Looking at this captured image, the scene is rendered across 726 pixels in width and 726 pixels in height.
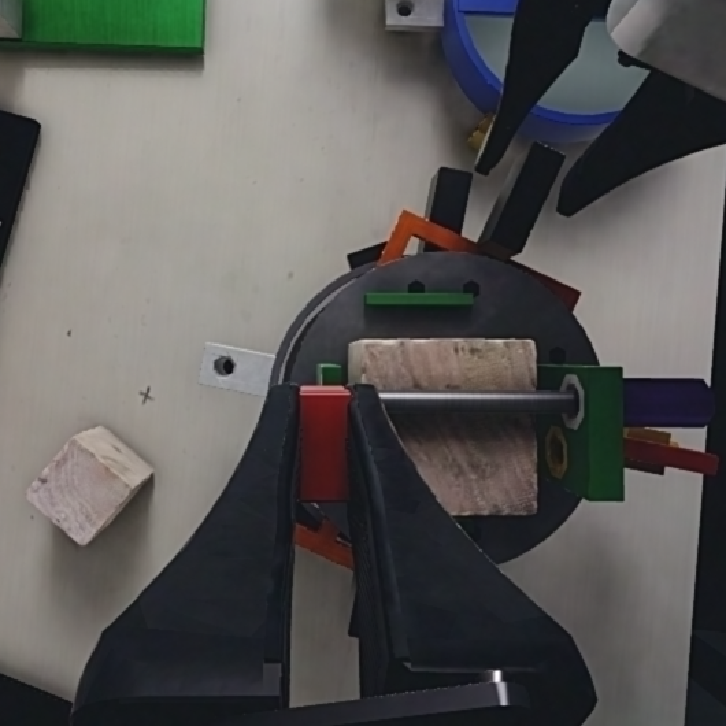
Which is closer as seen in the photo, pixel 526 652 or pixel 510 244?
pixel 526 652

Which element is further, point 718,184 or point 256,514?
point 718,184

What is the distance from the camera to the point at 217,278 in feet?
1.065

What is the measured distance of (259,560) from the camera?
8.9cm

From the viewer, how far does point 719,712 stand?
3.831 feet

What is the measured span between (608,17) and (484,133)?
20.2cm

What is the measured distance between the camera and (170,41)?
0.311 m

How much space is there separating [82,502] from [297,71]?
256 mm

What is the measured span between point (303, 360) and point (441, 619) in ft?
0.465

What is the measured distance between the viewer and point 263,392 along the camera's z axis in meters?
0.253

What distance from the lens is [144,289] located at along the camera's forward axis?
32.0cm

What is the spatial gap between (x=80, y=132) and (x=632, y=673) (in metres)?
0.431

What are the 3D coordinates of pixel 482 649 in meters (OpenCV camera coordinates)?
(0.014, 0.035, 0.076)

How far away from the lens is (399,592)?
8.5 cm

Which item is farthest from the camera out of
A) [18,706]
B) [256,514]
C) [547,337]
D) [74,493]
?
[18,706]

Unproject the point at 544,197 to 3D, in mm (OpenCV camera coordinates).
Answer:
(71, -66, 242)

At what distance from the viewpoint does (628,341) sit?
350 millimetres
